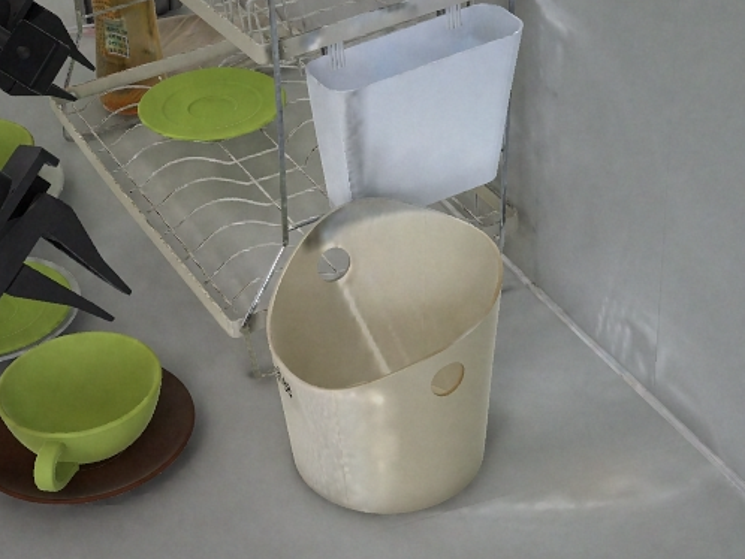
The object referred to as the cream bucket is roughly 0.204 m long.
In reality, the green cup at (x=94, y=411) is 0.109 m wide.
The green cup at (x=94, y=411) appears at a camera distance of 1.099 m.
